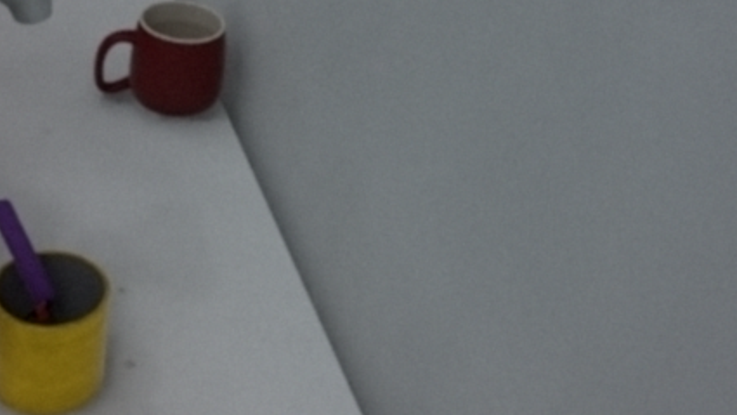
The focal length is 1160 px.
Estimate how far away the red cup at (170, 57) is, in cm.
106.0
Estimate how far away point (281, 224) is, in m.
0.999
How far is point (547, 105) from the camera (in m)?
0.585
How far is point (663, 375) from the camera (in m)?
0.504
